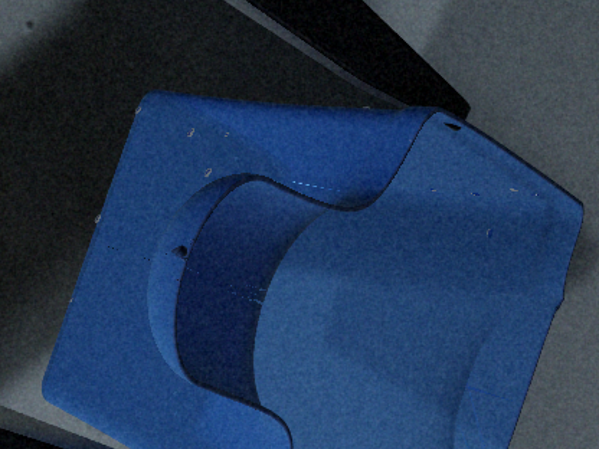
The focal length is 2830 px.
From the viewpoint of this photo, the spot at (229, 71) is 46.0 centimeters away.
The blue measuring cup at (272, 336) has a depth from the camera of 42.7 centimeters.
Measured from the camera, the spot at (442, 59) is 45.4 centimeters away.
A straight line from the blue measuring cup at (272, 336) to the spot at (563, 333) would be 5.0 centimeters long.
The spot at (314, 15) has a depth from the camera of 36.6 centimeters.
